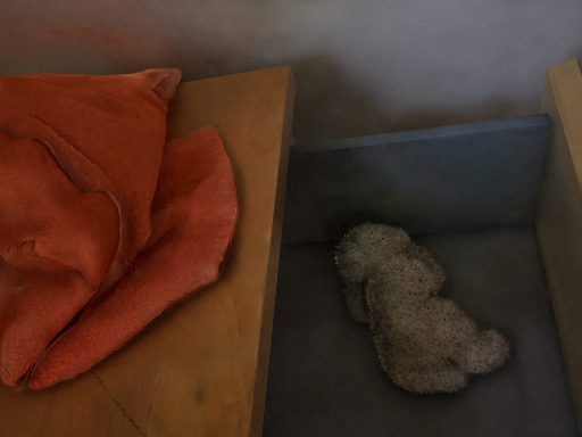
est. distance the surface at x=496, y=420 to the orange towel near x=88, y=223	15.3 inches.
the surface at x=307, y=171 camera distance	21.4 inches.
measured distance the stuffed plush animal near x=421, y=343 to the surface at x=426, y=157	6.8 inches.
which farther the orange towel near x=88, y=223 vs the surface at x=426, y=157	The surface at x=426, y=157.
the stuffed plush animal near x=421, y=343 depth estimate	19.6 inches.
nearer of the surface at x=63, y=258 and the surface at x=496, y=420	The surface at x=63, y=258.
